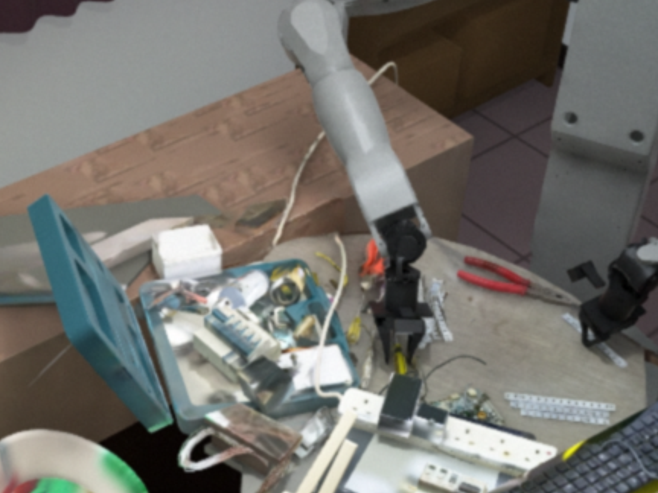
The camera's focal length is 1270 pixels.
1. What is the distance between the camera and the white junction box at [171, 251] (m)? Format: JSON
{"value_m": 2.27}
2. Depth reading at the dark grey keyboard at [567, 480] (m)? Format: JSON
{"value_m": 1.75}
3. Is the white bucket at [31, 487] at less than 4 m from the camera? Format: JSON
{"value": true}
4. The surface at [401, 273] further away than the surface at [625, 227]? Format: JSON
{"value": false}
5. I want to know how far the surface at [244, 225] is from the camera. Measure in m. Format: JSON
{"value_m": 2.43}
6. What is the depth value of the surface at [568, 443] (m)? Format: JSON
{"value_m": 2.10}
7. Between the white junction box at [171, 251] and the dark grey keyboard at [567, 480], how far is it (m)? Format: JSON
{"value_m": 0.86}
